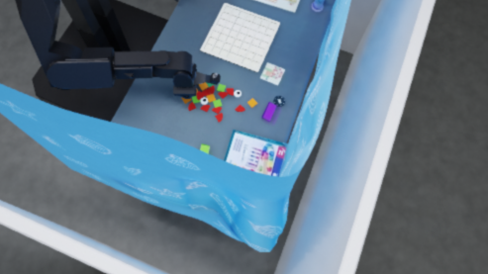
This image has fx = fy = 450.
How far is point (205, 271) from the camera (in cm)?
198.5
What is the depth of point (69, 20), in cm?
248.7
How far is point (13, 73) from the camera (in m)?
2.35
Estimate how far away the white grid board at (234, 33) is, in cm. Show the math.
Actual size ≈ 22.0 cm
Edges: (211, 25), (269, 47)
Size in the image = √((269 − 211)² + (47 − 25)²) = 62 px
Distance from the camera = focal length × actual size / size in the image = 450 × 22.0 / 62 = 159.7 cm
